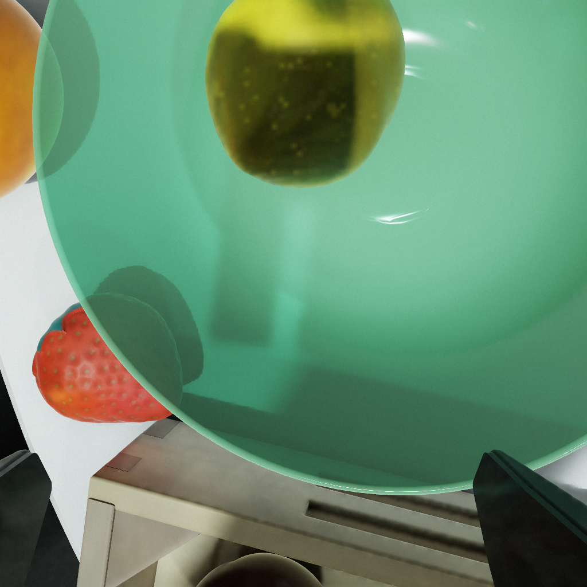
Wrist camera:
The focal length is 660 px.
Give the depth of the yellow toy fruit located at x=322, y=110 relative to the camera.
Answer: 164mm.
Work out how far the spot at x=578, y=467 is from the camera's viewpoint.
Answer: 222mm.
Between the yellow toy fruit located at x=322, y=110 and the spot at x=578, y=467, how far is it?
Answer: 148mm.
Distance of the spot at x=517, y=578 from the lens?
Answer: 96mm.
